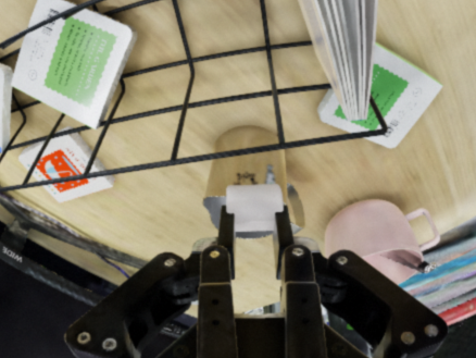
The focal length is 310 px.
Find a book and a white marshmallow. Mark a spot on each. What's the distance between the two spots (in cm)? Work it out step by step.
Book: at (463, 312), depth ≈ 45.0 cm
White marshmallow: at (261, 207), depth ≈ 15.9 cm
Offset in the image plane ≈ 48.0 cm
Depth offset = 45.0 − 15.9 = 29.1 cm
Straight-line distance = √(offset in the image plane² + depth offset²) = √(48.0² + 29.1²) = 56.1 cm
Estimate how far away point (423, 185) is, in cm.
37.0
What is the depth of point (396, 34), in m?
0.233
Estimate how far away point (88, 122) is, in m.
0.230
